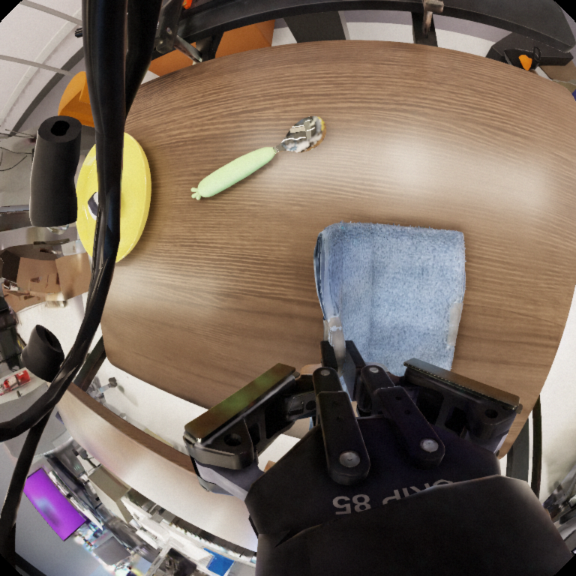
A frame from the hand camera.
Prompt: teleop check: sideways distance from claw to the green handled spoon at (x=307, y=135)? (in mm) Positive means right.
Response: -14

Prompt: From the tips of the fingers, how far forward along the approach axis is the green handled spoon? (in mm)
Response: 88

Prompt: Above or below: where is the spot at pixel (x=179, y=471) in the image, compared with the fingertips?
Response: below

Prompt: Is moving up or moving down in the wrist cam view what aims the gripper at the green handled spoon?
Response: up

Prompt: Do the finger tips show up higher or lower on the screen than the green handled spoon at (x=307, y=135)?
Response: lower

